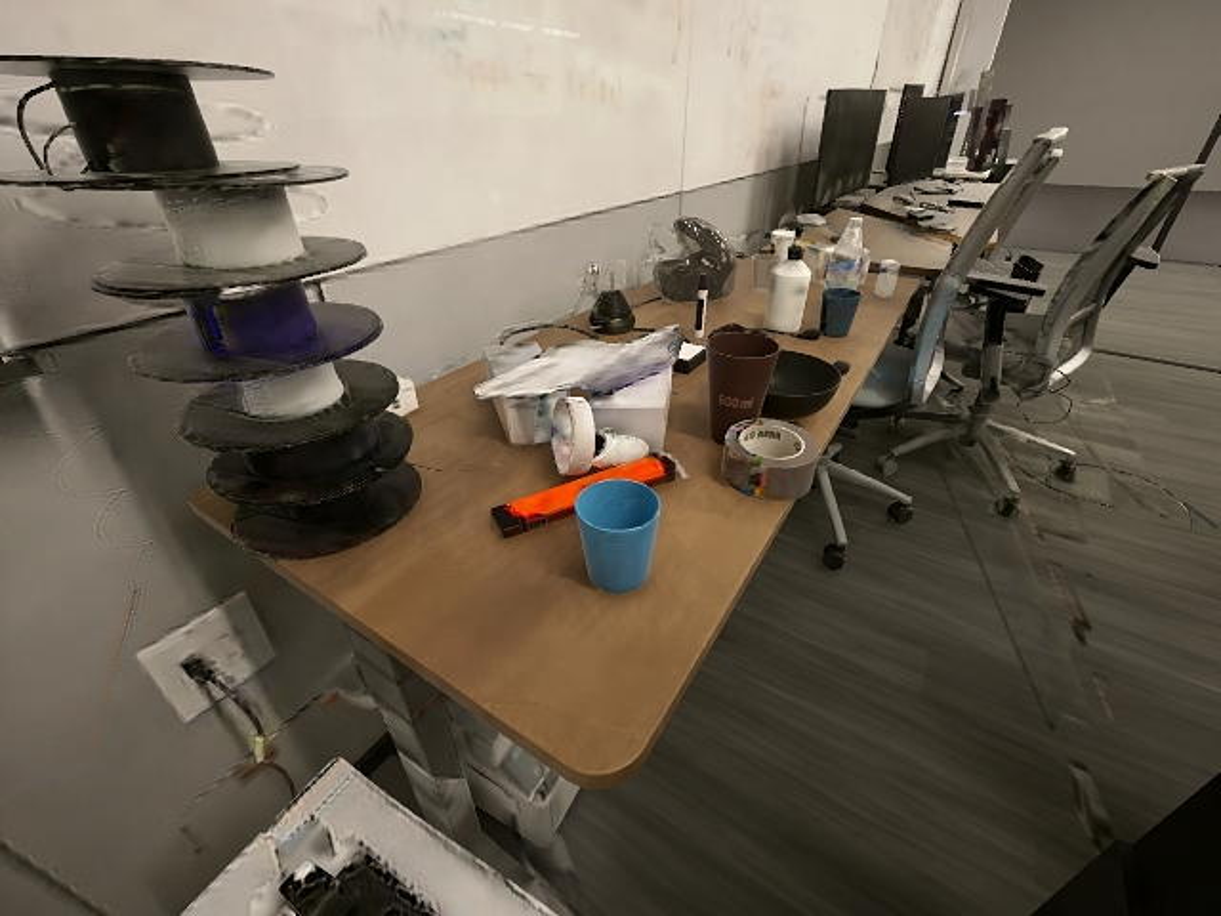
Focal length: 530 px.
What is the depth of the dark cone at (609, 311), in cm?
102.6
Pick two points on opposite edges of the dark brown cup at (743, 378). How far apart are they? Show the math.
Real size ≈ 12.1 cm
Opposite edges: (743, 332), (743, 421)
Apparent size = 421 − 332 = 89 px
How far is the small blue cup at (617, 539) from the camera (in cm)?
49.3
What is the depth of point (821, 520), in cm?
171.1
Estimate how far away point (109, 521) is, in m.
0.613
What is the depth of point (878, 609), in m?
1.402
